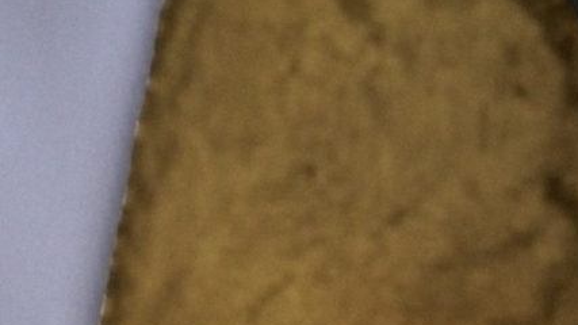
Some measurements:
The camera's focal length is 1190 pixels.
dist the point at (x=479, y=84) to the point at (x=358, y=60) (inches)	0.6
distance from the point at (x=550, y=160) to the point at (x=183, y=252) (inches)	1.9
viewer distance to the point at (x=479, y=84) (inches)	5.9
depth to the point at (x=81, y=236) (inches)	6.1
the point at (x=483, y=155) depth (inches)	5.9
